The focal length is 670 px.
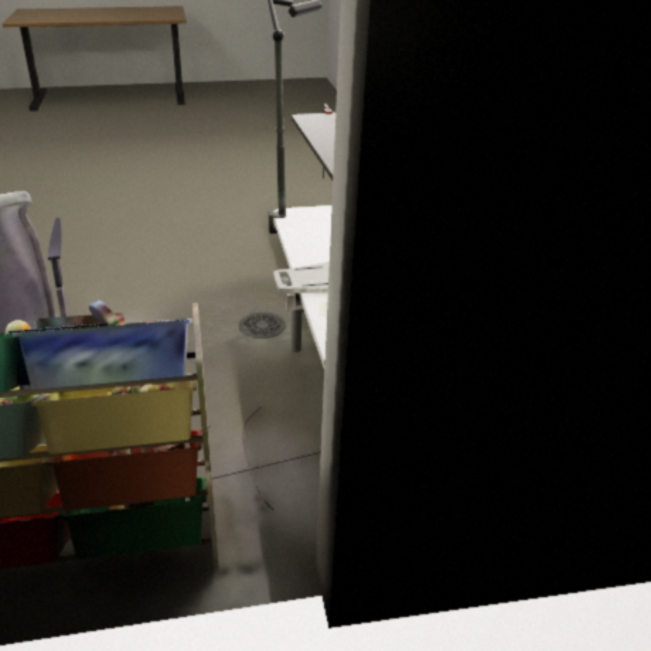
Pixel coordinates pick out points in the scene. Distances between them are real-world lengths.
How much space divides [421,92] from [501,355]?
615 mm

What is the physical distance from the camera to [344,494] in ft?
5.30

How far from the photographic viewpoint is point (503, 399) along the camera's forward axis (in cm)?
153.9

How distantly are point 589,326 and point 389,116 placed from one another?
0.67 meters

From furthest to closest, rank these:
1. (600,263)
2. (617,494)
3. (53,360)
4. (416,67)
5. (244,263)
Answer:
(244,263), (617,494), (53,360), (600,263), (416,67)

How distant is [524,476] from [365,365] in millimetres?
586

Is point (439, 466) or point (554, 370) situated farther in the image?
point (439, 466)

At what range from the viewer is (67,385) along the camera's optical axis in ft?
5.01

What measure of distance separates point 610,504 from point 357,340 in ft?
3.13

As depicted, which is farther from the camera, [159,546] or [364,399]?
[159,546]

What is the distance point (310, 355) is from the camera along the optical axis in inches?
115.94

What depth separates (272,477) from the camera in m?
2.34

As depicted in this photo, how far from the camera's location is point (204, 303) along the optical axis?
3270 millimetres

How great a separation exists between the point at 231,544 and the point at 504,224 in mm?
1361

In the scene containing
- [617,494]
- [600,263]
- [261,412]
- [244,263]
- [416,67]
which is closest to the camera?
[416,67]

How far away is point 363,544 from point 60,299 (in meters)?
1.39

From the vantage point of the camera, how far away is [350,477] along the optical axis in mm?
1585

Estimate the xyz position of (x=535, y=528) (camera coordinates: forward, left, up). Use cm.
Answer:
(183.5, -56.2, -54.5)

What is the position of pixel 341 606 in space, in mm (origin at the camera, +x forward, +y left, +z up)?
(1868, -44, -777)

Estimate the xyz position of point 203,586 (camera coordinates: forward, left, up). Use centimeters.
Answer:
(197.5, 36.3, -77.2)

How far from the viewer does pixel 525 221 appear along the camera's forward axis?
4.215 feet

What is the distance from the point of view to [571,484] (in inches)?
69.23

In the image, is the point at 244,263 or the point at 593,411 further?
the point at 244,263
